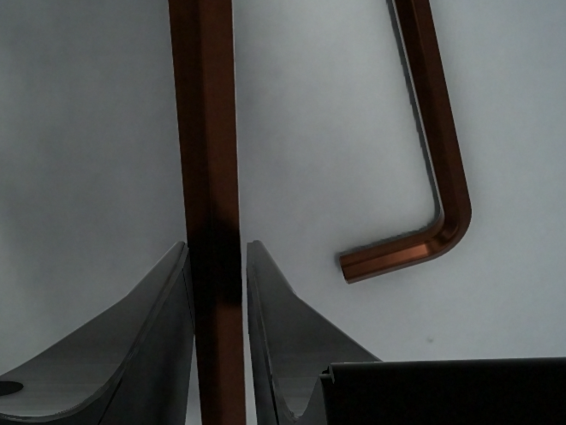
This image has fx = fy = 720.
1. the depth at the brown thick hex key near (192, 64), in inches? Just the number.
4.6
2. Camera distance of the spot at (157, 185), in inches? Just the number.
7.9
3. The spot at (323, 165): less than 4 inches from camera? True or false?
false
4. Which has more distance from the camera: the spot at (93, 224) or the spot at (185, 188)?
spot at (93, 224)
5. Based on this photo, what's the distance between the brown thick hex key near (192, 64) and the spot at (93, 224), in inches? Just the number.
3.9
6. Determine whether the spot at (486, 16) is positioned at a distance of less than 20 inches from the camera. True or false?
true
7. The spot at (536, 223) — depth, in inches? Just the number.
8.6
